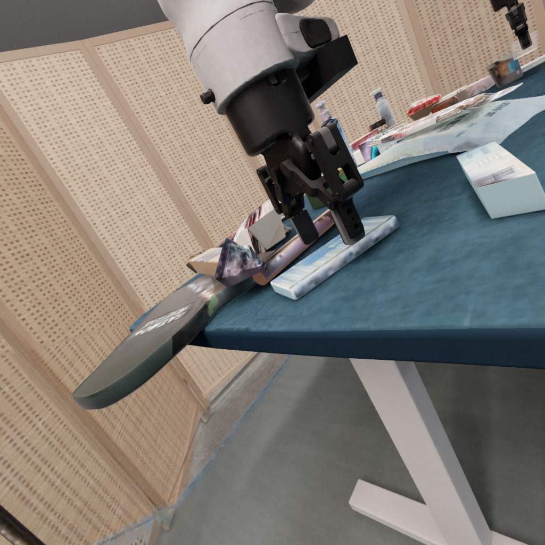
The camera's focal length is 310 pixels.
Query: Which of the food container near (497, 73) and the dark racket case near (154, 351) is at the front, depth-wise?
Result: It looks like the dark racket case is nearer.
Query: Which of the surface at (69, 349) and the surface at (358, 137) is at the front, depth-wise?
Result: It looks like the surface at (69, 349) is nearer.
Query: Which of the surface at (117, 541) and the surface at (204, 214) is at the front, depth-wise?
Result: It looks like the surface at (117, 541) is nearer.
Query: Which of the surface at (483, 263) and the surface at (138, 60) is at the front, depth-wise?
Result: It looks like the surface at (483, 263) is nearer.
Query: Need depth of the surface at (441, 138) from the camera. (Unit: centimeters) No need to be exact.
Result: The camera is 53 cm from the surface at (441, 138).
Query: Let me check the distance from the surface at (69, 349) to the food container near (497, 73). (Unit: centimeters) No need to be exact.
Result: Straight line: 160 cm.
